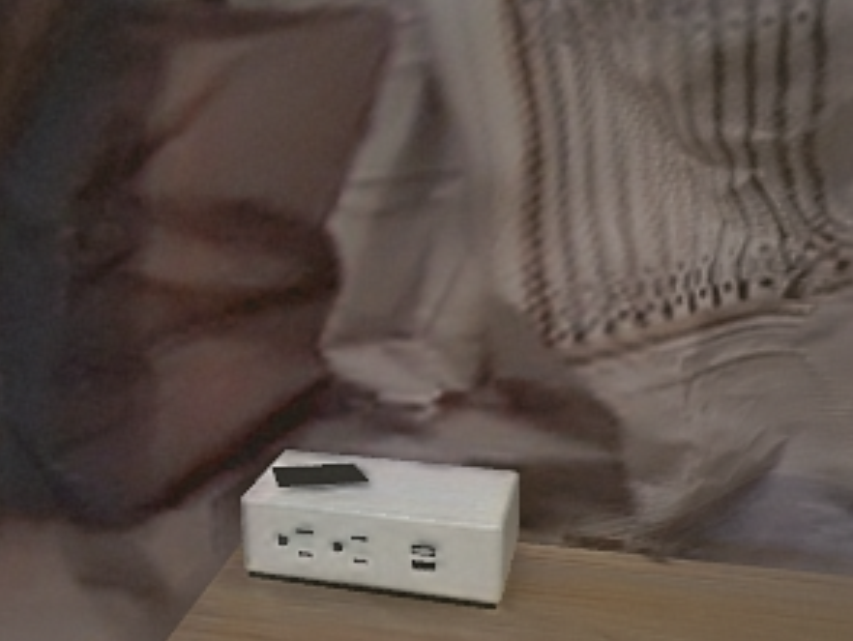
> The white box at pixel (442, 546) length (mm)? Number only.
146
